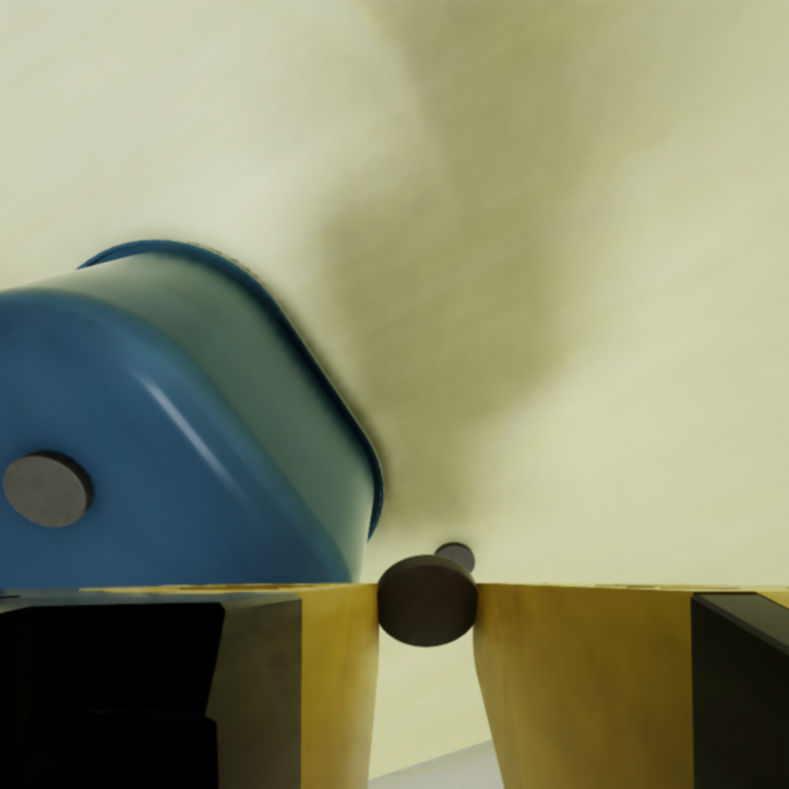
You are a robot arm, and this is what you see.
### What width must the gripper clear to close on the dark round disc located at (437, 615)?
0.7 inches

